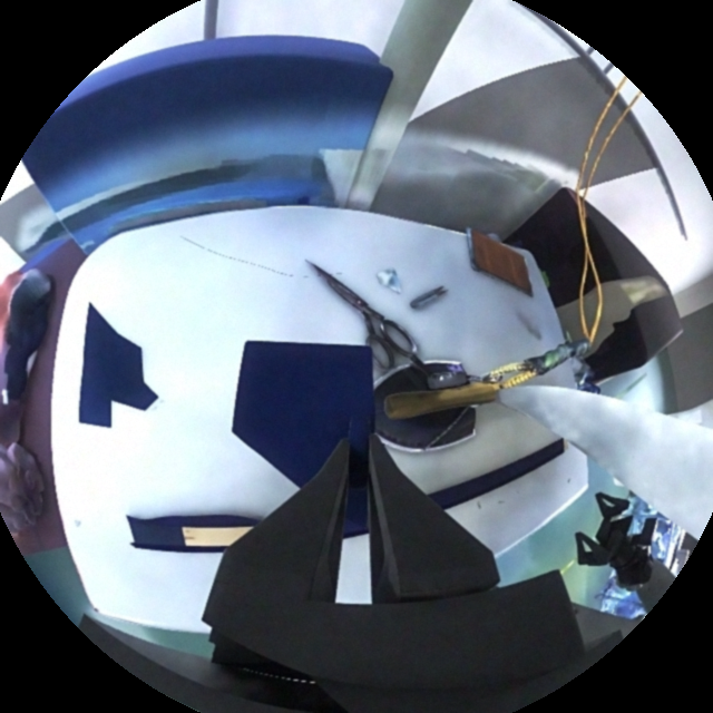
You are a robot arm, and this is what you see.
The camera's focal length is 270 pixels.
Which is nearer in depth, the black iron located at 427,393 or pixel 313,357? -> Between pixel 313,357 and the black iron located at 427,393, the nearer to the camera turns out to be pixel 313,357.
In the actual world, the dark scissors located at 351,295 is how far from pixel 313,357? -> Measured in 3D, the distance from the dark scissors located at 351,295 to pixel 313,357 is 36 centimetres.
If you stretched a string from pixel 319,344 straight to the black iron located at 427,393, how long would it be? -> From pixel 319,344 to the black iron located at 427,393 it is 24 centimetres.
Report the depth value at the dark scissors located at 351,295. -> The estimated depth of the dark scissors located at 351,295 from the camera is 48 centimetres.
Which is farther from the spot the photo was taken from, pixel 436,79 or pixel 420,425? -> Of pixel 436,79 and pixel 420,425, the more remote from the camera is pixel 436,79.
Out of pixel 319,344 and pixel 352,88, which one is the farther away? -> Between pixel 319,344 and pixel 352,88, the object deeper in the scene is pixel 352,88.
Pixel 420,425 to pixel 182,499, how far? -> The straight-line distance between pixel 420,425 and pixel 182,499 is 41 centimetres.
